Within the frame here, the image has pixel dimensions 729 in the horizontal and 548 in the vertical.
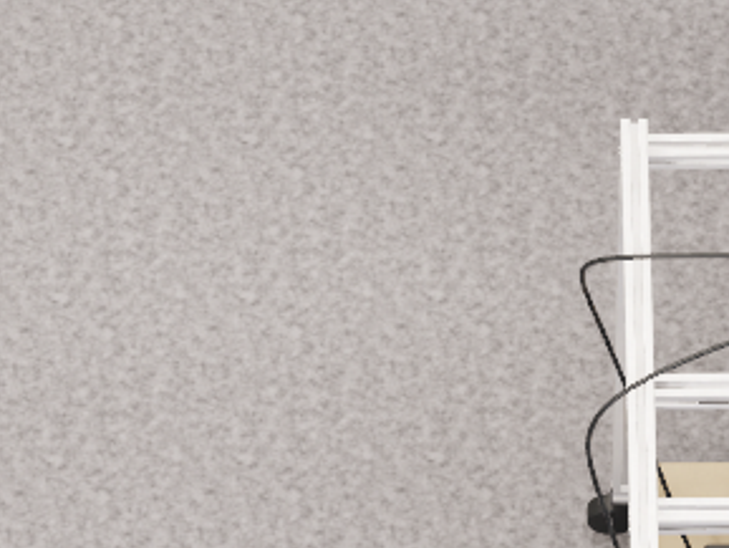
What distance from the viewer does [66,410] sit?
519.0 cm

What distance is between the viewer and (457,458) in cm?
515.6

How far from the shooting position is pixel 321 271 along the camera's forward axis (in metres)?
5.257

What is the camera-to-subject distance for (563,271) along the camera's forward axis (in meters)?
5.251

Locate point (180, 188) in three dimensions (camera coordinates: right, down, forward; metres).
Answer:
(-0.159, -0.074, 5.305)

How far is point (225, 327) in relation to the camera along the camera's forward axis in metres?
5.230

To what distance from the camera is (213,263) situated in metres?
5.263

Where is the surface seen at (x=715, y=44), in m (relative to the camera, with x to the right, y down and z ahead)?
(0.305, -0.200, 5.371)

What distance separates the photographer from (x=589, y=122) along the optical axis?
5.331m

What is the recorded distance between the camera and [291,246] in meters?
5.271

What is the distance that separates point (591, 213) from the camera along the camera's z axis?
528.2 cm

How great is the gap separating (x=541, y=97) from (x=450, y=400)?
315mm

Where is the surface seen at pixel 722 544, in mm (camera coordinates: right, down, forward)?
(289, 218, 4968)
